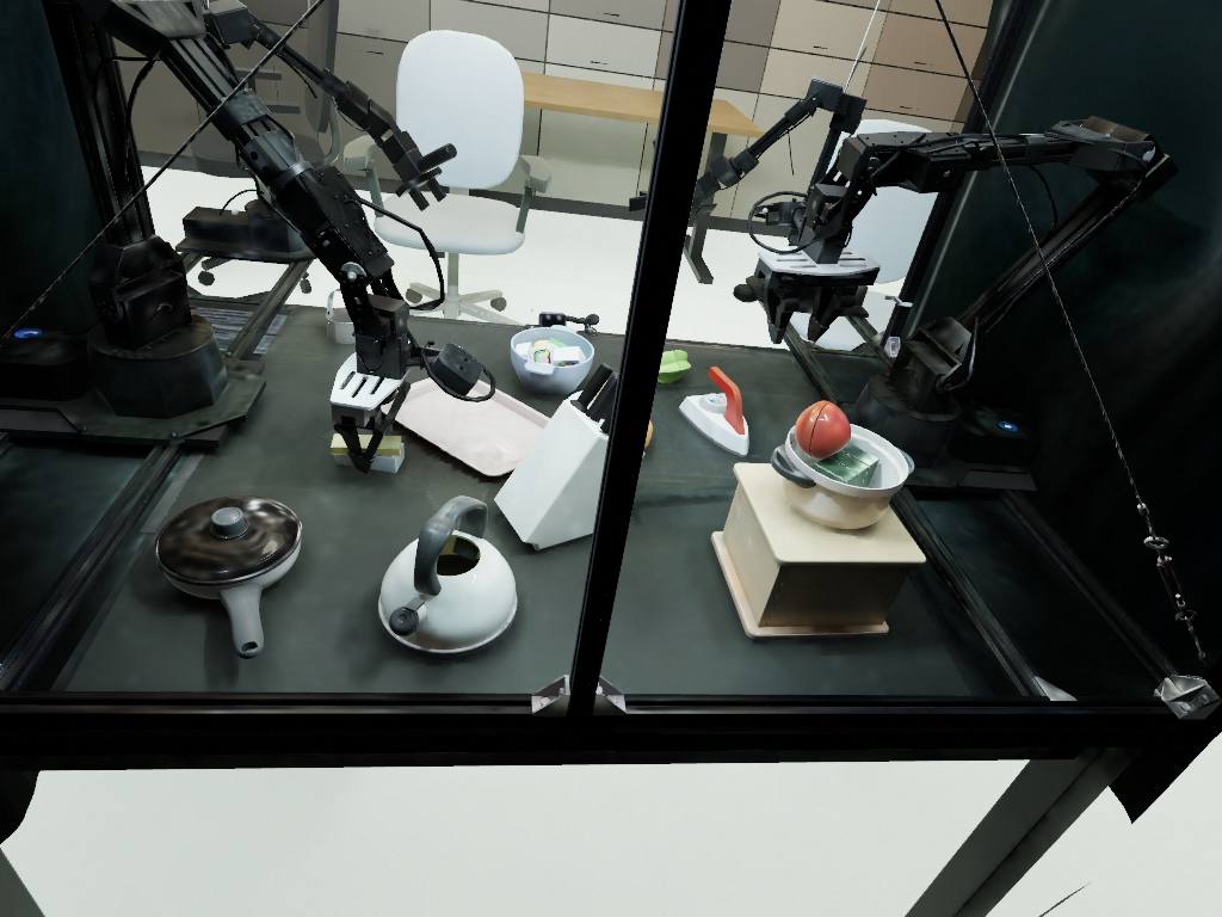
### How wide do my fingers need to spread to hold the red tomato? [m] A rough figure will do. Tell me briefly.
The real-world width of the red tomato is close to 0.05 meters.

### Estimate depth: the frying pan. [m] A rough figure will do. Tell me briefly.
Along the camera's viewing axis, the frying pan is 0.61 meters out.

